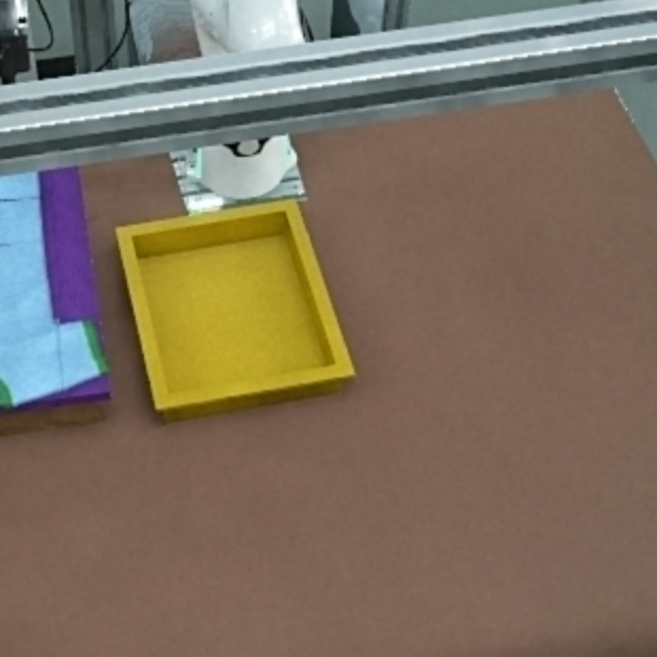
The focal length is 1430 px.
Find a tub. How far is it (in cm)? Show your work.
Location: (234, 268)
Endpoints: (137, 326), (326, 292)
Size in the image = √((326 - 137)² + (326 - 292)²) = 192 px
Actual size ≈ 28.8 cm
Distance from the camera = focal length × actual size / size in the image = 1430 × 28.8 / 192 = 214.5 cm
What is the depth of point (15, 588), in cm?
192.7
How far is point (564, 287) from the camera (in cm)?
220.6
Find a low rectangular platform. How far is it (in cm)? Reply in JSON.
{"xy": [30, 414], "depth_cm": 204.7}
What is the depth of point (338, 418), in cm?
207.4
